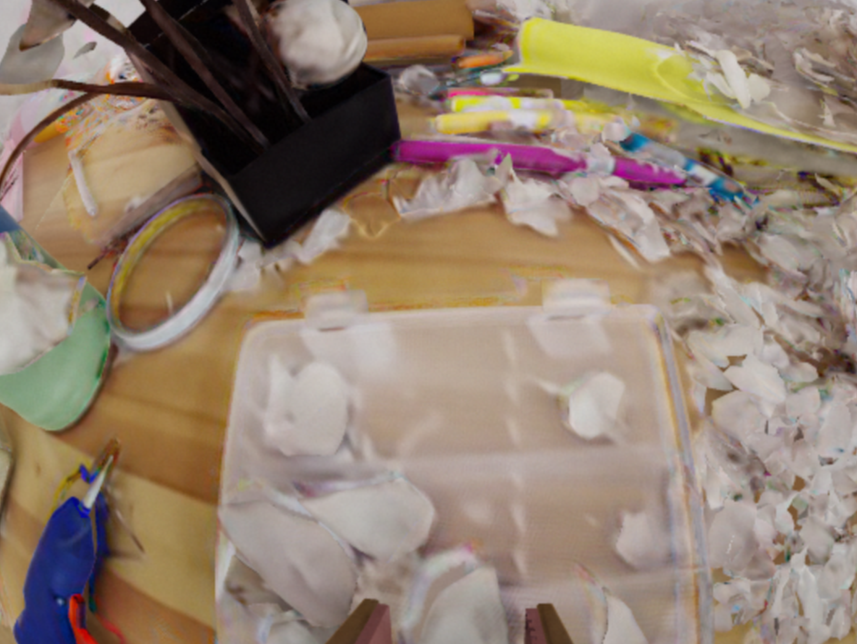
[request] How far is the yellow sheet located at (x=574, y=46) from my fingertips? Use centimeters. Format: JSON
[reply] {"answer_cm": 27.3}
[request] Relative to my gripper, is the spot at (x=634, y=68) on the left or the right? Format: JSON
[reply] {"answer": "right"}
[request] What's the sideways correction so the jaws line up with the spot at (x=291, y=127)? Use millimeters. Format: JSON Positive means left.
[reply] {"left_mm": 82}
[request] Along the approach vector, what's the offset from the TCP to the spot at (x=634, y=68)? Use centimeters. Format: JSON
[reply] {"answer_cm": 5.6}
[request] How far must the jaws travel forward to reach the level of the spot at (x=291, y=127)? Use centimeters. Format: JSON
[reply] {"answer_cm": 4.4}
